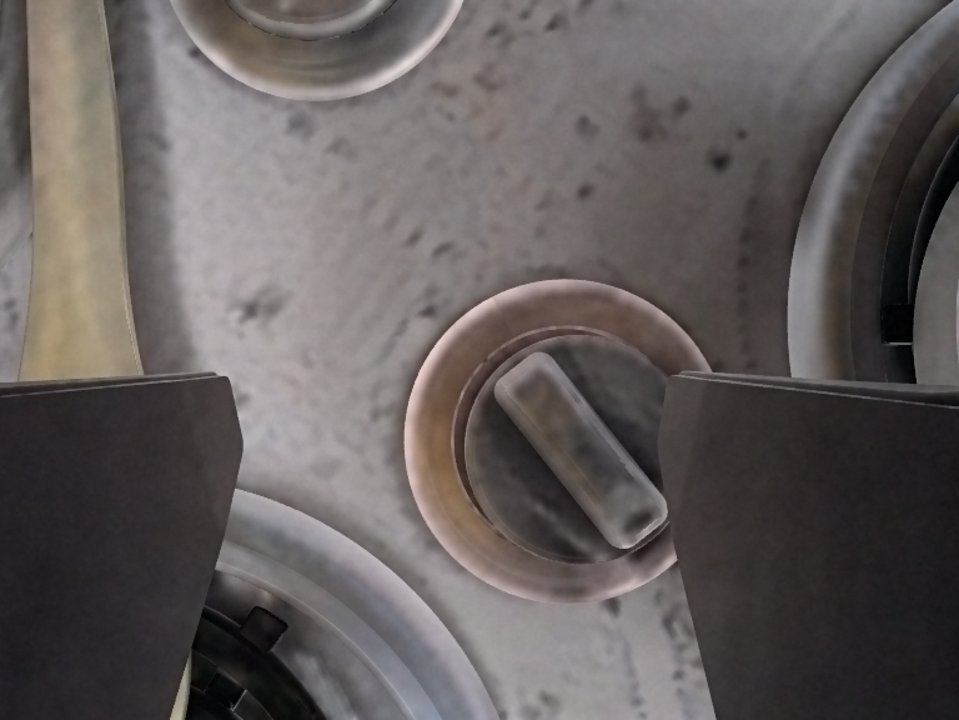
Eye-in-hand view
How far to the left or right of where the gripper is pointing is the wooden spoon near (93,305)?
(A) left: 6 cm
(B) right: 6 cm
A
In image terms, is the stove knob near (572,458) left of the end effector?
(A) Yes
(B) No
B
camera to the stove knob near (572,458) distance pls
(A) 16 cm
(B) 10 cm
A
Robot, is the spot at (769,50) under 5 cm from your finger tips?
(A) No
(B) Yes
A
Exercise: find the lateral displacement from the fingertips to the spot at (681,300).
(A) left: 4 cm
(B) right: 4 cm
B
fingertips to the spot at (621,396) under 4 cm?
(A) No
(B) Yes
A
